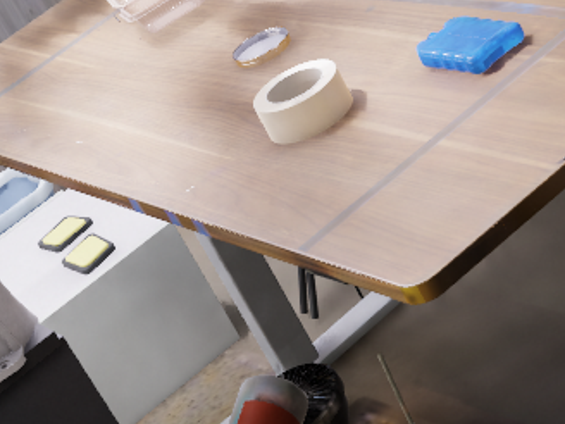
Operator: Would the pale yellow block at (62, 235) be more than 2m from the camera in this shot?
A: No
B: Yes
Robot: B: Yes
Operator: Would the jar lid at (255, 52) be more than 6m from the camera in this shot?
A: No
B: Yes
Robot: A: No
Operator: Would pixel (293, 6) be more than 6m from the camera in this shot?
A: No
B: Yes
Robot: A: No
